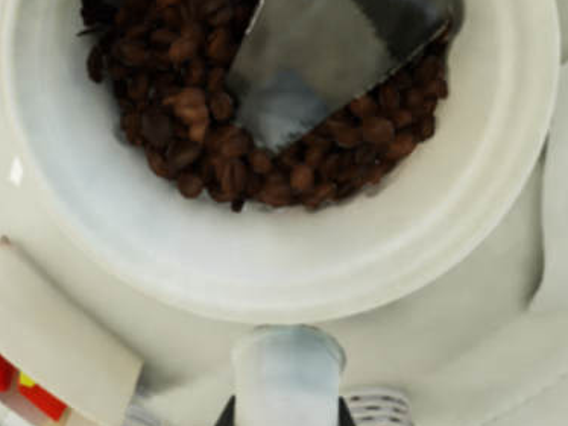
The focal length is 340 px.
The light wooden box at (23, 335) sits 15 cm from the camera.
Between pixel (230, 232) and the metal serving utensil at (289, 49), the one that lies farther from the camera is pixel (230, 232).
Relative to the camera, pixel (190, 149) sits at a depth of 11 cm.
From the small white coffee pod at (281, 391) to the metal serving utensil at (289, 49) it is 11 cm.
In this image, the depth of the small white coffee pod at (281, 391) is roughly 10 cm.
